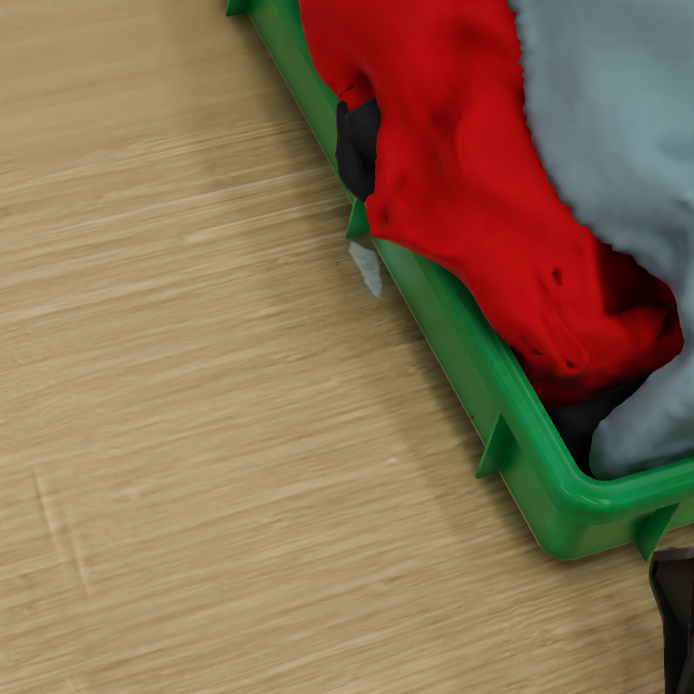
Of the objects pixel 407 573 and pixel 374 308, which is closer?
pixel 407 573

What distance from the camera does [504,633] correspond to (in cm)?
90.4

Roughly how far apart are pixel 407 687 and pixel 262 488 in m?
0.097

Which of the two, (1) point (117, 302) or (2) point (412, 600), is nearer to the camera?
(2) point (412, 600)

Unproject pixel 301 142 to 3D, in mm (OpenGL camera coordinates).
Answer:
(-19, 87, -1033)

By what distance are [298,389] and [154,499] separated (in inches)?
3.09

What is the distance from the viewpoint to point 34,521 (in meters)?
0.898

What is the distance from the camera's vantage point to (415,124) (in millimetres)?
905

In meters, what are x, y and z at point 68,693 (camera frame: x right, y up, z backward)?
(-0.098, -0.122, -0.859)

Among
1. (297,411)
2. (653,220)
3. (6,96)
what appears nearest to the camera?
(653,220)

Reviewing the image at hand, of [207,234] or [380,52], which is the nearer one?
[380,52]

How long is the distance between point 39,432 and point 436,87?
19.8cm

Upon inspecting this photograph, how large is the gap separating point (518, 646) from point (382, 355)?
0.137 m

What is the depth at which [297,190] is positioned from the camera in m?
1.017

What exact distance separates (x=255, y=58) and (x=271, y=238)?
100 millimetres

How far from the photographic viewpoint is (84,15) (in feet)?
3.462

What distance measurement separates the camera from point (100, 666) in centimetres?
86.7

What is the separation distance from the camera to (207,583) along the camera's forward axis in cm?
89.5

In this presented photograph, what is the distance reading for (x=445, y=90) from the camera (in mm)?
903

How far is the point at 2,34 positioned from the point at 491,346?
277 mm

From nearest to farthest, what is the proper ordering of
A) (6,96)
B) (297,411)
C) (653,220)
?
(653,220), (297,411), (6,96)

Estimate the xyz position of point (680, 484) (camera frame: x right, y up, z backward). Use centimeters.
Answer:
(12.1, -5.0, -88.1)

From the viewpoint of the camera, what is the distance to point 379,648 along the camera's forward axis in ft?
2.924
